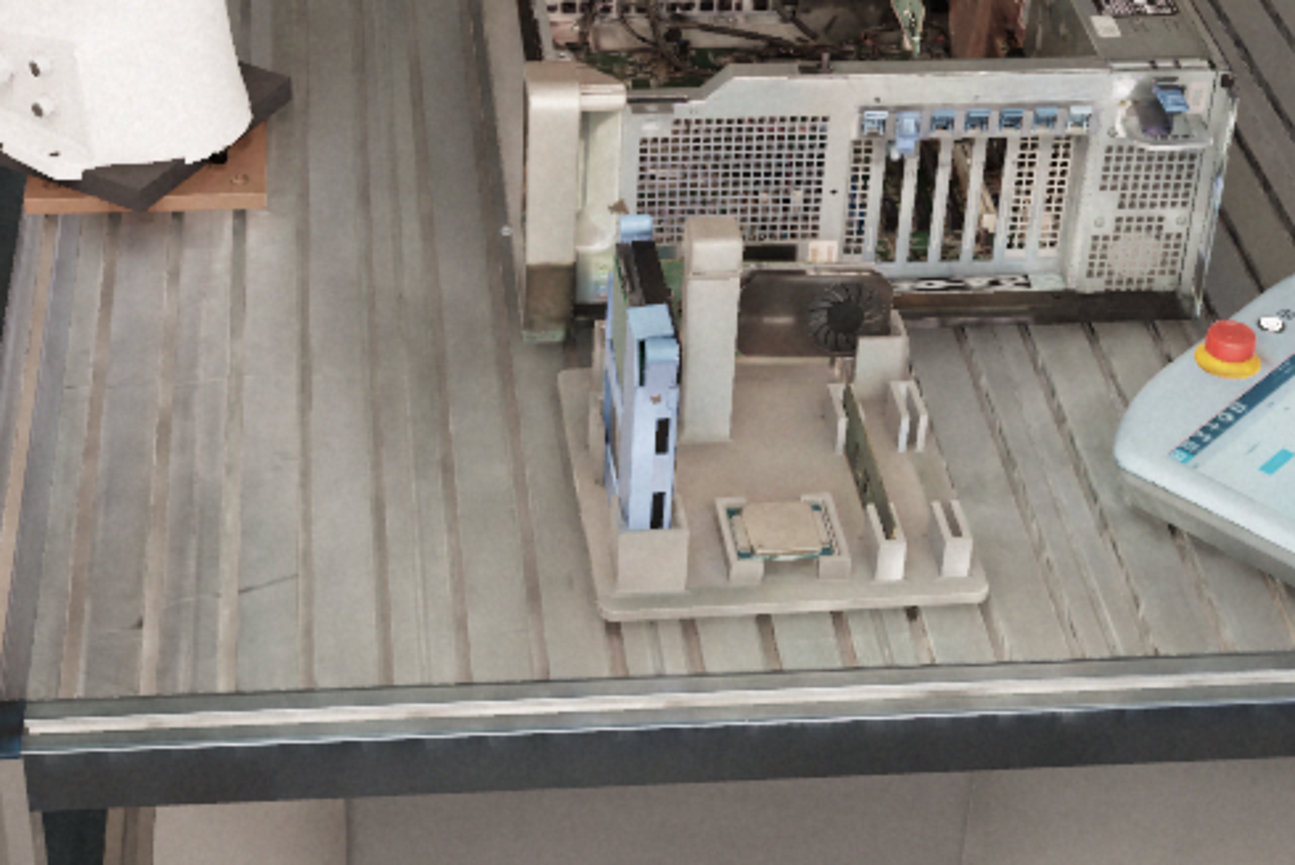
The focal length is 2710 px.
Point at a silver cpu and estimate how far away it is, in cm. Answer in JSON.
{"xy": [796, 522], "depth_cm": 146.2}
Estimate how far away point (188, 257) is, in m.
1.70
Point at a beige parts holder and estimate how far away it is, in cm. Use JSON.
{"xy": [799, 408], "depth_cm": 157.4}
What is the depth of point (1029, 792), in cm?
229.3
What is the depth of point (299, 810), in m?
2.25
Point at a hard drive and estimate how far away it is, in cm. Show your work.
Position in the image: (630, 416)
Opposite edges: (636, 528), (650, 215)
Apparent span = √((650 - 636)² + (528 - 215)²) = 313 px
Real span ≈ 16.6 cm
Distance = focal length × real span / apparent span = 2710 × 16.6 / 313 = 143.7 cm
